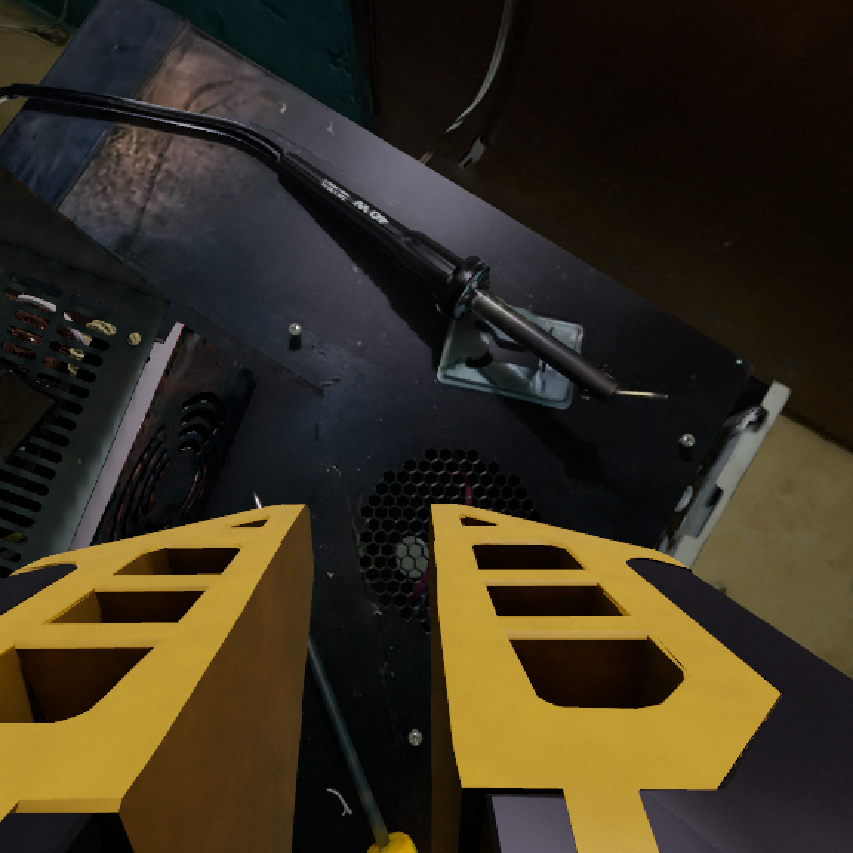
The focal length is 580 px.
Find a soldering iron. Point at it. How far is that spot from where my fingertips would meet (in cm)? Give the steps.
Where the fingertips would meet: at (370, 528), depth ~ 9.0 cm
Soldering iron: at (449, 277), depth ~ 22.5 cm
Ahead = object depth - fingertip depth = 22.5 - 9.0 = 13.5 cm
Right of the fingertips ~ 2.3 cm
Down from the fingertips ~ -7.4 cm
Total distance = sqrt(ahead**2 + right**2 + down**2) = sqrt(13.5**2 + 2.3**2 + (-7.4)**2) = 15.6 cm
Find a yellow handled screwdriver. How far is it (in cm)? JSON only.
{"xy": [399, 844], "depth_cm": 22.5}
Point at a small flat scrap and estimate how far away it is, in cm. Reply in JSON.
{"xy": [9, 421], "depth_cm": 16.3}
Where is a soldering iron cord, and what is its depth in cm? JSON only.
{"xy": [160, 114], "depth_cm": 25.8}
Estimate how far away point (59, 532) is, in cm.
16.4
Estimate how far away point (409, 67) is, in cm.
49.2
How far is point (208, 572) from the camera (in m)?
0.068
